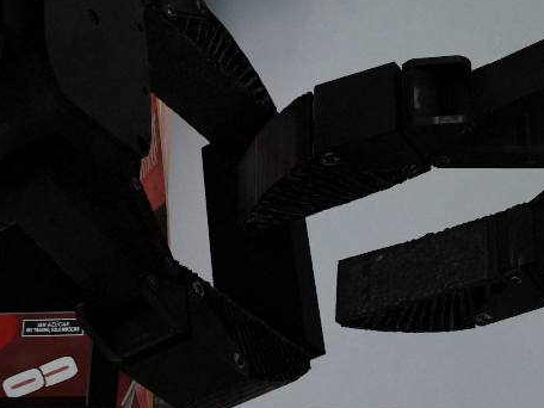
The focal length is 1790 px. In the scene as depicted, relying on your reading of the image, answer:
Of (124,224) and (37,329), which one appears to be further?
(37,329)

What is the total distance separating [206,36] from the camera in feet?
2.036

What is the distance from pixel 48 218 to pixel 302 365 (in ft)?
0.366

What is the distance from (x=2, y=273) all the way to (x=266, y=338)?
150mm

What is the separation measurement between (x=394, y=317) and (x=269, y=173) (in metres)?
0.095

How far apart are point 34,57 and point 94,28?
0.032m

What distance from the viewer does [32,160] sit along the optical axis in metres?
0.495

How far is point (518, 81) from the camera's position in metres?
0.528

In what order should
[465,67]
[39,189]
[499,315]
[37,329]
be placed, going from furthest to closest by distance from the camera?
[37,329] → [499,315] → [465,67] → [39,189]

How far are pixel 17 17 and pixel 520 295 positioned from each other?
8.29 inches

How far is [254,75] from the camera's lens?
63.5 cm

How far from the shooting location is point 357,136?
538 millimetres

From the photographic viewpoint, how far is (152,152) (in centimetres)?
70.2

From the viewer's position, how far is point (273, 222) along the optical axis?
0.573 metres

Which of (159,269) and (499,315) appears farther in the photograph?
(499,315)

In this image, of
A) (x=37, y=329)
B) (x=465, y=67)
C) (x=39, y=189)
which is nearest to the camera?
(x=39, y=189)

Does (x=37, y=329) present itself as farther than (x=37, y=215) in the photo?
Yes

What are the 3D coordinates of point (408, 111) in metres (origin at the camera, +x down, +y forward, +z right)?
(-0.028, 0.535, 0.041)

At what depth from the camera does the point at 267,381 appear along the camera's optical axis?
54.4 centimetres

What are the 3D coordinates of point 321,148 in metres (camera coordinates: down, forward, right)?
(-0.017, 0.542, 0.015)

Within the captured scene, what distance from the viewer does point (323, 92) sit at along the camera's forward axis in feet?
1.819

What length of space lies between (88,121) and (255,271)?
12.6 cm

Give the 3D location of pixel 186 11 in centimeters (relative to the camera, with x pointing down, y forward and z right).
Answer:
(-6.5, 60.5, -2.9)
